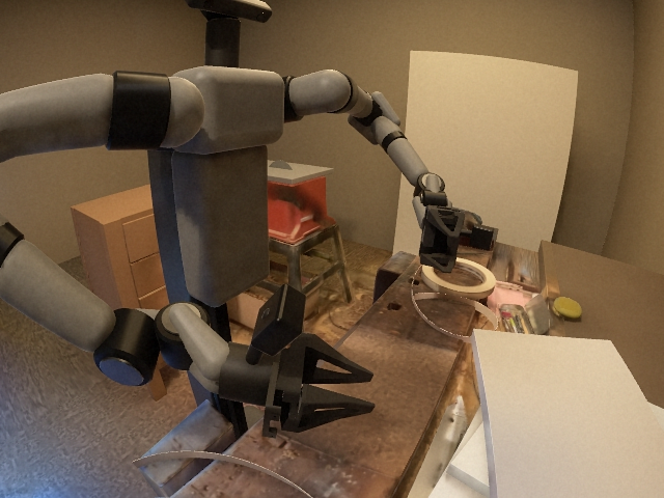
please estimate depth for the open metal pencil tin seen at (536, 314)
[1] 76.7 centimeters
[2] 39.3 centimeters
[1]
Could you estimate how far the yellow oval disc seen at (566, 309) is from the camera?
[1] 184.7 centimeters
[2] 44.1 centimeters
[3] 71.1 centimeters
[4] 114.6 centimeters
[3]
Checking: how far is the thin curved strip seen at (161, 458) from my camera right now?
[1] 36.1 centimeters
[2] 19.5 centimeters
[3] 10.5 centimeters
[1]
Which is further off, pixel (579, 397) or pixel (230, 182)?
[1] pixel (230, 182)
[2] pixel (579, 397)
[1]
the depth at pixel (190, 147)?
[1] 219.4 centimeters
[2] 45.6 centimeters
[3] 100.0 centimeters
[2]
